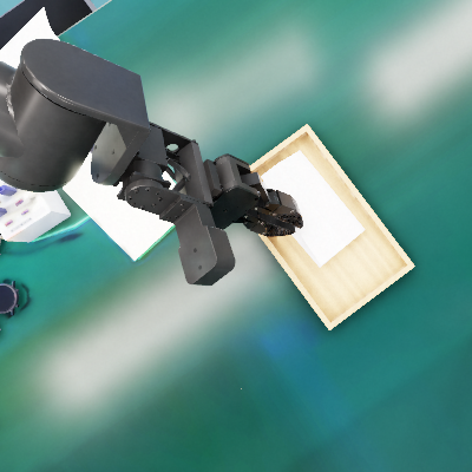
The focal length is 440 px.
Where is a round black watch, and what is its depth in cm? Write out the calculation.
Location: (5, 296)
Edges: (4, 283), (4, 313)
Size in the image = 313 - 283 = 30 px
Physical size ≈ 4.6 cm
Depth = focal length · physical size / size in the image = 440 · 4.6 / 30 = 67.5 cm
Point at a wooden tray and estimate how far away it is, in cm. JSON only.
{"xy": [254, 165], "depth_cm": 66.8}
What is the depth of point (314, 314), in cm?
67.9
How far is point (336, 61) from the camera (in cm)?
70.2
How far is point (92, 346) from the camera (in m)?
0.679
